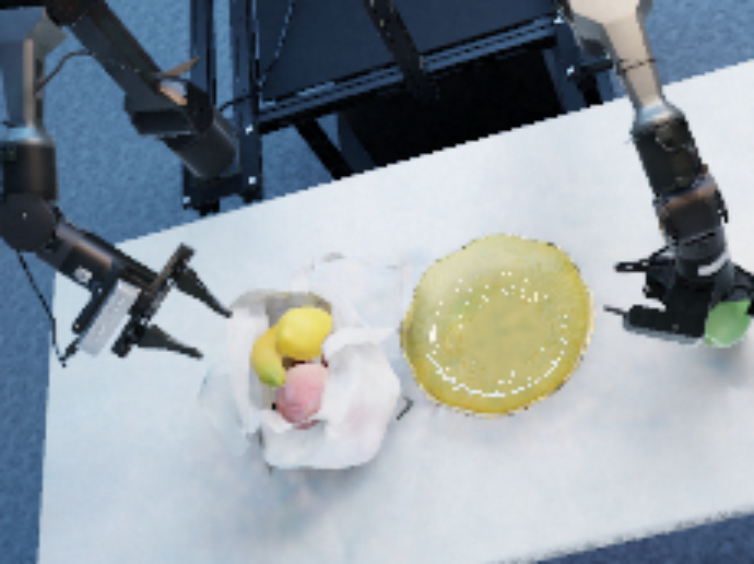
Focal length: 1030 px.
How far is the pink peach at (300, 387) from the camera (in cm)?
117.3
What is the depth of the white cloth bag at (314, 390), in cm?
132.0
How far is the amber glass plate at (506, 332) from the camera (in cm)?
129.4
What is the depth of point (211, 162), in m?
1.474
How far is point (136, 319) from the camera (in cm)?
115.1
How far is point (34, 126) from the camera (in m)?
1.127
